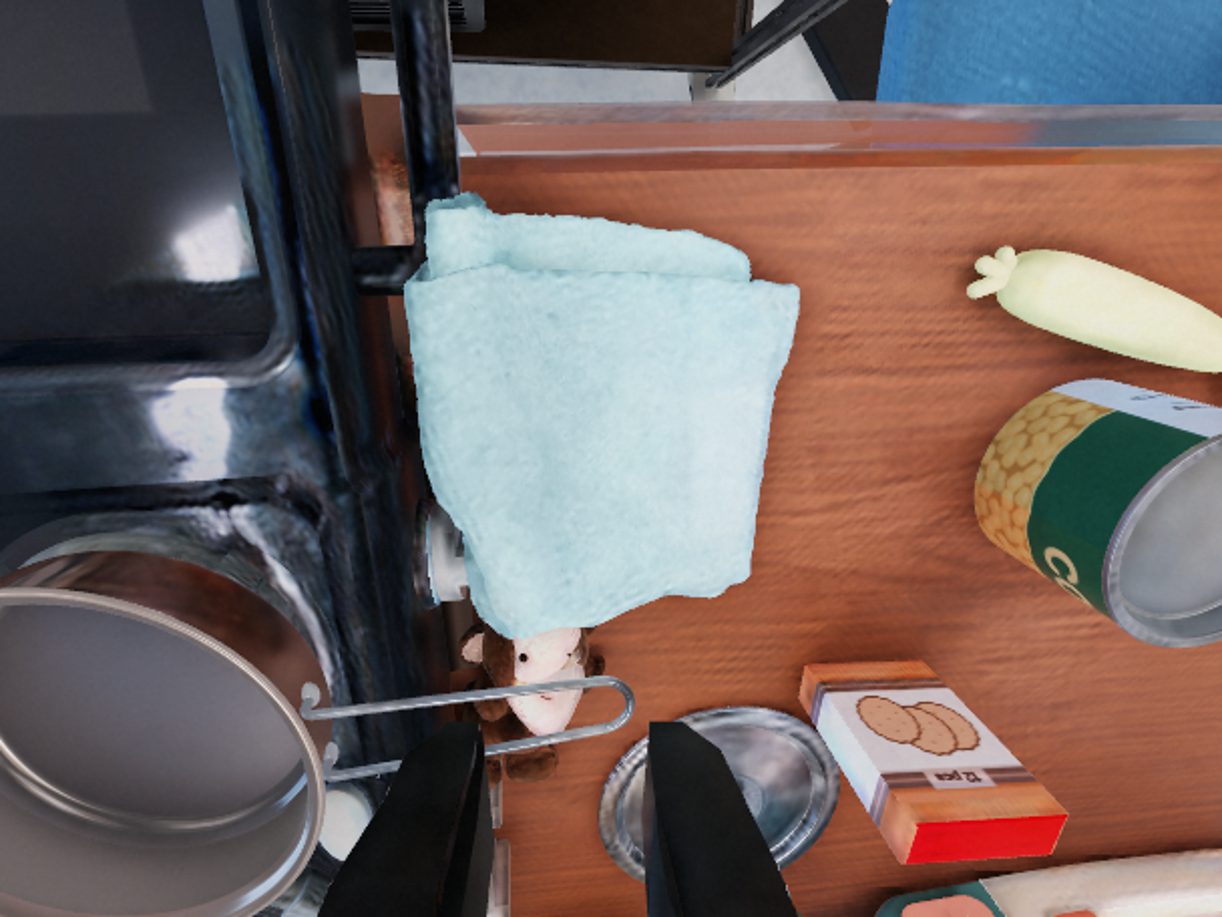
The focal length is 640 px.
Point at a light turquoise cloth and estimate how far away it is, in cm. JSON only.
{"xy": [585, 431], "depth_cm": 17.9}
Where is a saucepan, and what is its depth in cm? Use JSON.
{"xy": [43, 692], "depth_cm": 15.6}
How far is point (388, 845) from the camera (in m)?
0.086
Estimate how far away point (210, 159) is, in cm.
15.4
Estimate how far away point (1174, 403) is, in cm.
18.1
